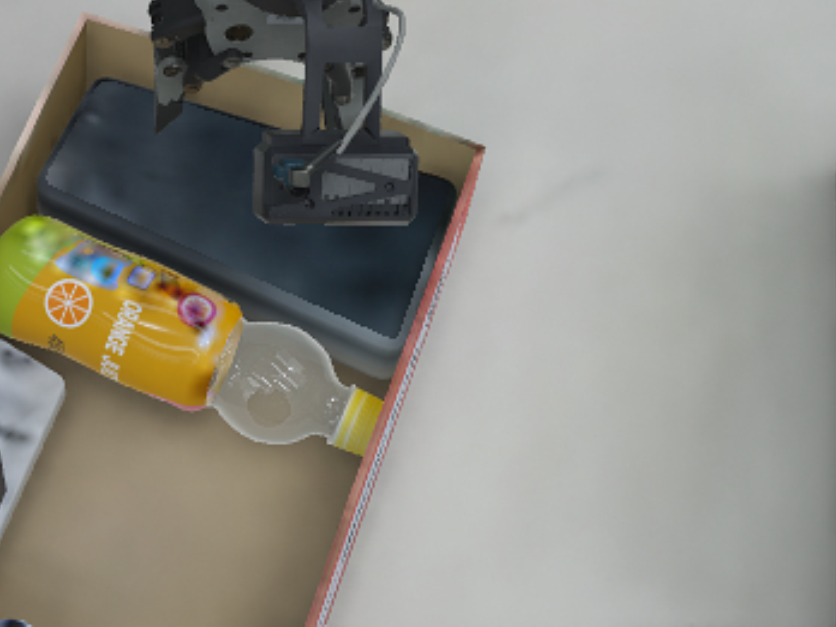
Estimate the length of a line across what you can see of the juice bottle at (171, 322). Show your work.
Physical size ≈ 6.2 cm
Edge pixels: (142, 391), (190, 278)
Size in the image = √((190 - 142)² + (391 - 278)²) = 123 px
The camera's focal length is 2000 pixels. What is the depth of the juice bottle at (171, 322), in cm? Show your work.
Distance from the camera = focal length · physical size / size in the image = 2000 · 6.2 / 123 = 100.8 cm
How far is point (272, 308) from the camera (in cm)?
104.5
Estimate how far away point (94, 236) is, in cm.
106.6
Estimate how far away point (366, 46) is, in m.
0.84
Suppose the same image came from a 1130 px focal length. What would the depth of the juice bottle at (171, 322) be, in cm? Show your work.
Distance from the camera = focal length · physical size / size in the image = 1130 · 6.2 / 123 = 57.0 cm
